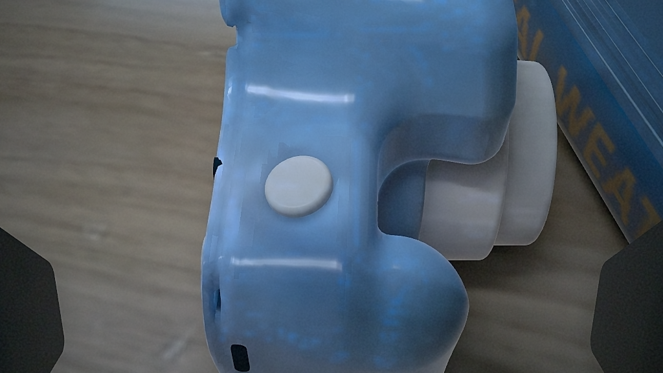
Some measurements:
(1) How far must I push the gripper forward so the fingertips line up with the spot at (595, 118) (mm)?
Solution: The spot at (595, 118) lies ahead of the gripper tips, along the gripper axis, by 43 mm.
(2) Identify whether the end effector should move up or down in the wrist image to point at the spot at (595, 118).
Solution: To line up on the spot at (595, 118), the camera view shows the gripper should go up.
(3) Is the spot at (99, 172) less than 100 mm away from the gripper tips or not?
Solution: yes
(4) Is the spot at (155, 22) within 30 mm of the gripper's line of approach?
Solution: no
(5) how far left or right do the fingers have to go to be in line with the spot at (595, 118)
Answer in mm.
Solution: The sideways correction needed to align the end effector with the spot at (595, 118) is 45 mm right.
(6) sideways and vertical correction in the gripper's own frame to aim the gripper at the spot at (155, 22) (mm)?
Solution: The alignment correction needed for the spot at (155, 22) in the gripper frame is 41 mm left and 18 mm up.
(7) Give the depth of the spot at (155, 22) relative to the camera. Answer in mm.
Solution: In camera coordinates, the spot at (155, 22) has a depth of 171 mm.
